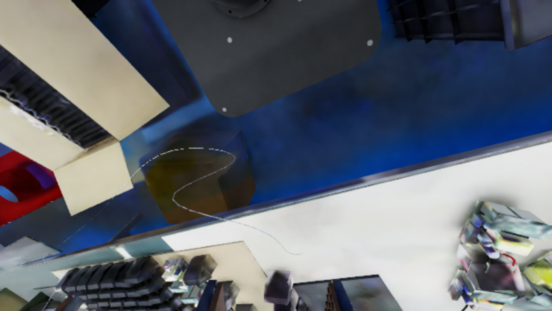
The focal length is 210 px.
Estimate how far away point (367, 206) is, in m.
0.268
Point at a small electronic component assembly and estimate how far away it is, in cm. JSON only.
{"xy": [492, 270], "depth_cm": 23.4}
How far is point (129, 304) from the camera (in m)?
0.444
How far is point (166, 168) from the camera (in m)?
0.871
